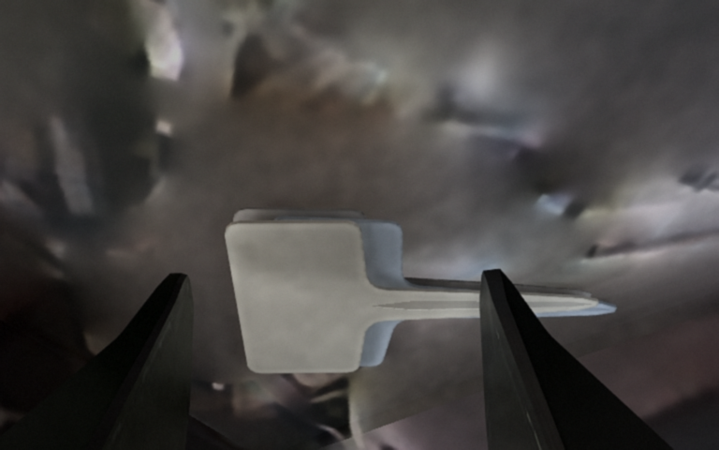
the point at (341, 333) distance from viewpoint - 199mm
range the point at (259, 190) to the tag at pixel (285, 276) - 26mm
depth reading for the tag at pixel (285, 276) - 182mm
